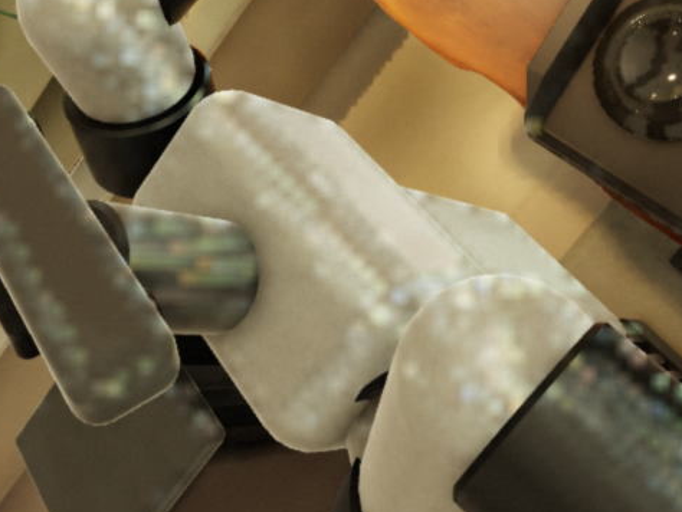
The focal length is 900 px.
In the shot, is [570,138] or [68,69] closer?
[68,69]

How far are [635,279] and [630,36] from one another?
0.568 meters

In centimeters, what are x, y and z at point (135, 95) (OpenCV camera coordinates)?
(-12.0, -9.3, 51.3)

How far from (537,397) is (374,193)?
0.213 meters

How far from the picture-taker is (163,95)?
0.526 metres

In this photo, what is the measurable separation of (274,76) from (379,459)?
63.76 inches

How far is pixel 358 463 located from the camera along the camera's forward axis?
0.446 metres

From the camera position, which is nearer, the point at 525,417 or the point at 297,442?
the point at 525,417

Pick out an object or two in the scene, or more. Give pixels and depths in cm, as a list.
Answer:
- black saucer [651, 84]: 88.6 cm

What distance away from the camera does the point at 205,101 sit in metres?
0.505

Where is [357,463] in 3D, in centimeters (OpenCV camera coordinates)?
(0.7, 9.8, 44.7)

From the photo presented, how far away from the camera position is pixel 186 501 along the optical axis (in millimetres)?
522

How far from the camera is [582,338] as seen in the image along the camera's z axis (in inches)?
12.79

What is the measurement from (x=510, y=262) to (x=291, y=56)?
132.0 centimetres

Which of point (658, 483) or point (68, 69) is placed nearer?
point (658, 483)

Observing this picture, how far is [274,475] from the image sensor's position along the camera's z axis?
0.574 meters

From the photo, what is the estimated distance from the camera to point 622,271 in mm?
1395

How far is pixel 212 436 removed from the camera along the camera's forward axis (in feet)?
1.574
